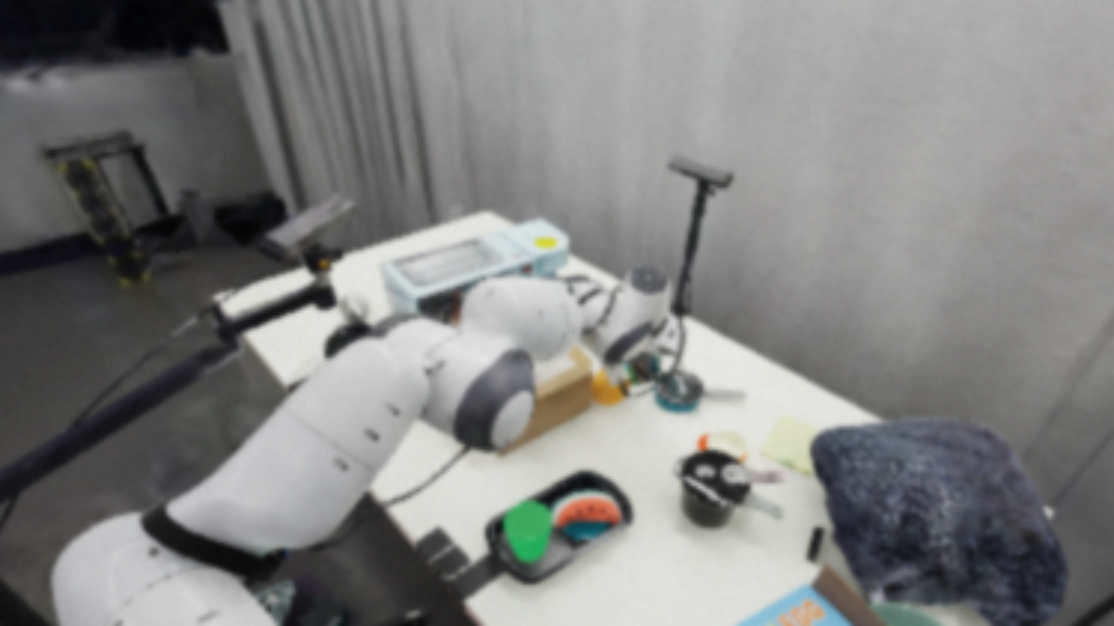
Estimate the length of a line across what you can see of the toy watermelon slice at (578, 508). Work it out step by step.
Physical size: about 11.4 cm
Edges: (551, 511), (616, 504)
Size in pixels = sqrt((616 - 551)^2 + (511 - 504)^2) = 65 px
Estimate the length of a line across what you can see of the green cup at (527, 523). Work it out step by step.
Physical size: about 9.4 cm
Edges: (527, 501), (527, 560)
Size in pixels = 560 - 501 = 59 px
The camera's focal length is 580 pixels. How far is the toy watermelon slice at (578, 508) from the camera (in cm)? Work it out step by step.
Depth = focal length * physical size / size in pixels = 580 * 11.4 / 65 = 101.7 cm
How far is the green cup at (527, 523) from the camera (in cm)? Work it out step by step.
Depth = focal length * physical size / size in pixels = 580 * 9.4 / 59 = 92.4 cm
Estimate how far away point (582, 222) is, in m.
2.133
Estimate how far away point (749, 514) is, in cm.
106.6
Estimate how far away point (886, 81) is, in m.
1.217
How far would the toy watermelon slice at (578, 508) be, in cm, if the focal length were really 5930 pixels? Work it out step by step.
Depth = focal length * physical size / size in pixels = 5930 * 11.4 / 65 = 1040.0 cm
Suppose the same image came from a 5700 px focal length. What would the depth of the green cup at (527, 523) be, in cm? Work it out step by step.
Depth = focal length * physical size / size in pixels = 5700 * 9.4 / 59 = 908.1 cm
